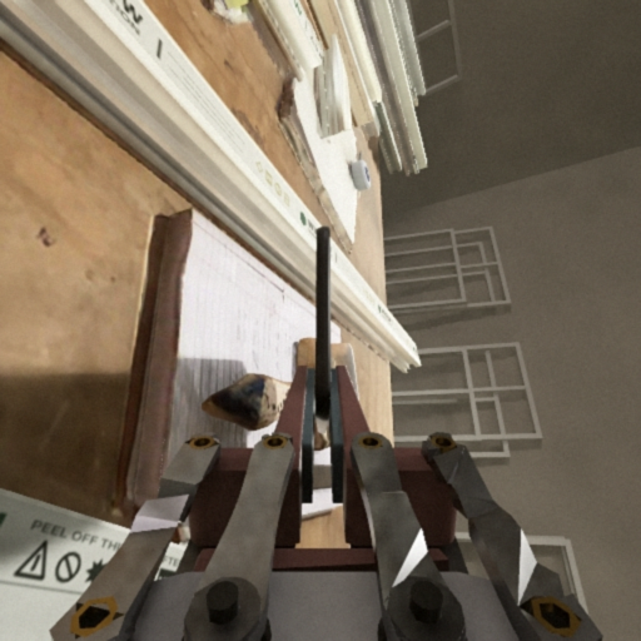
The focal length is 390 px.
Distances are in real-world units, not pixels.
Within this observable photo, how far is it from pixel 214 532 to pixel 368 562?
1.87 inches

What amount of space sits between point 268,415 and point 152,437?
0.089 m

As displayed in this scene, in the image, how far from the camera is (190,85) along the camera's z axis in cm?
27.6

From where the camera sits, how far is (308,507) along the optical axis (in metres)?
0.379

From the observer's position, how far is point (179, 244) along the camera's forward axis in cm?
28.6

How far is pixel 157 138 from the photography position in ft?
0.927

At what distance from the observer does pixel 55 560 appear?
5.94 inches

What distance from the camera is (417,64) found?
1.250 m

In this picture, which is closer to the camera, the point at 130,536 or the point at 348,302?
the point at 130,536

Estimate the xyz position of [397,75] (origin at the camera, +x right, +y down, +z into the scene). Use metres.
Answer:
(0.200, -0.636, 1.022)

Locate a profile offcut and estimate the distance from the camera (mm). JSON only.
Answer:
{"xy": [331, 80], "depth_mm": 713}

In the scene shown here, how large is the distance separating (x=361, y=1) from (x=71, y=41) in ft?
2.951

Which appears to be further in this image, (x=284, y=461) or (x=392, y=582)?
(x=284, y=461)

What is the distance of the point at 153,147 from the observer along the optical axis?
0.287m

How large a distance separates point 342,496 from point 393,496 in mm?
37

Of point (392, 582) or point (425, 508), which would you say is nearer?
point (392, 582)

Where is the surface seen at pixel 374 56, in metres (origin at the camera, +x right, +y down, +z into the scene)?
(0.134, -0.649, 0.969)

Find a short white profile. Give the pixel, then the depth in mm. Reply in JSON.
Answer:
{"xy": [301, 45], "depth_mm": 564}

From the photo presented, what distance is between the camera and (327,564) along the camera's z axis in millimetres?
70

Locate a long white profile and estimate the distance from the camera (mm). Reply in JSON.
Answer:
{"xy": [137, 84], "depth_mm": 246}
